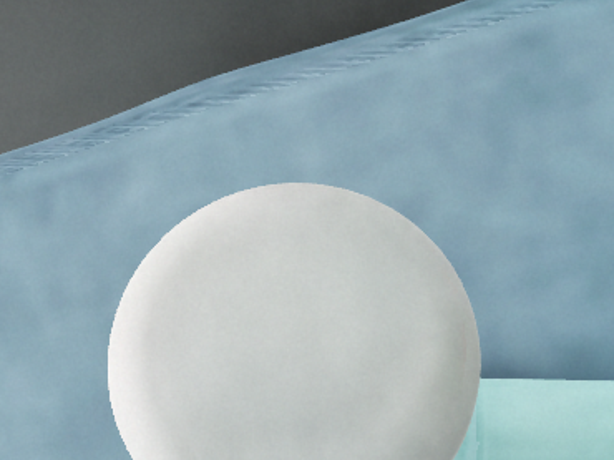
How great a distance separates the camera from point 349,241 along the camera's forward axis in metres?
0.13

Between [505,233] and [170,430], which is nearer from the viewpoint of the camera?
[170,430]

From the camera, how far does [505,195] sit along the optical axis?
0.21 metres

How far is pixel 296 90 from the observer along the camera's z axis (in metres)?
0.22

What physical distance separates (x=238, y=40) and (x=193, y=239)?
72.2 centimetres

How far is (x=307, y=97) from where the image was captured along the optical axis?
0.726 ft

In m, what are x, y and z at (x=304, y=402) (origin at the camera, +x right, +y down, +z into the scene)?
(0.000, 0.015, 0.128)

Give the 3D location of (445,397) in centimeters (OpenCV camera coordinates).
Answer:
(1.2, 1.5, 12.8)

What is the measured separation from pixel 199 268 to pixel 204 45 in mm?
730

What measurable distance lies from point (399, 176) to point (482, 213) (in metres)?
0.01

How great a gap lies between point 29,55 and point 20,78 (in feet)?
0.05

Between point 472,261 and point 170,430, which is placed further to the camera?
point 472,261

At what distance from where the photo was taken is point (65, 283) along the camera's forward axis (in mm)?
224

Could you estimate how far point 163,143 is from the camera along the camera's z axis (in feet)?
0.74

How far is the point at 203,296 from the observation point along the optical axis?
0.432 feet

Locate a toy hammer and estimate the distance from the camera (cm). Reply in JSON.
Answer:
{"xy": [287, 318], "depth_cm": 13.0}

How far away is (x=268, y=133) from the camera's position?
0.725 feet
